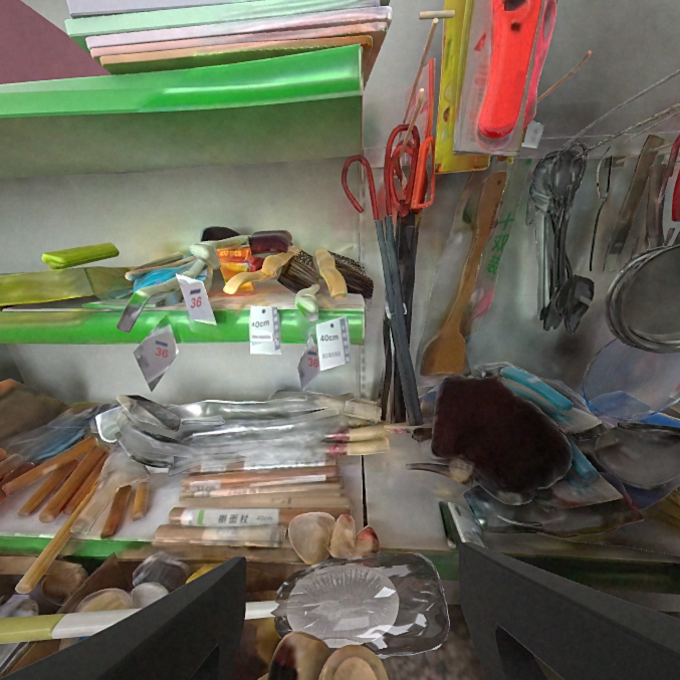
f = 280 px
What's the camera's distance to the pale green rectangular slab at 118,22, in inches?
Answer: 10.6in.
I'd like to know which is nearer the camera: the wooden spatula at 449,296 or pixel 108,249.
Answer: Pixel 108,249.
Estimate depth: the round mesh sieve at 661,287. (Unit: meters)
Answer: 0.432m.
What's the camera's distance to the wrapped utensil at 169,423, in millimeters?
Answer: 489mm.
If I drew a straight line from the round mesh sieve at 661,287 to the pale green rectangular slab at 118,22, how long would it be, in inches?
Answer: 29.6in.
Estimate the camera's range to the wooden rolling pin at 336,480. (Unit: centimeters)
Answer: 50.6cm.
